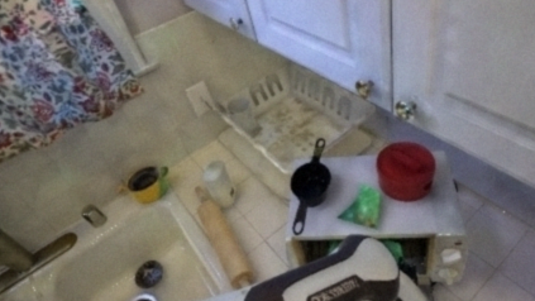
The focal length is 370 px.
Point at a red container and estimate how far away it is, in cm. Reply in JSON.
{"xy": [402, 163], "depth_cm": 76.0}
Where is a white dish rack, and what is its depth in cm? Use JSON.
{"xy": [281, 151], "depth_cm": 120.2}
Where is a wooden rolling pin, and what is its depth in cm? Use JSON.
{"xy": [238, 271], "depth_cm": 86.4}
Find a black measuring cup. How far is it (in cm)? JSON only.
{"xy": [310, 181], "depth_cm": 83.3}
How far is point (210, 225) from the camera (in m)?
0.977
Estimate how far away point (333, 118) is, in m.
1.262
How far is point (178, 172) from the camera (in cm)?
123.0
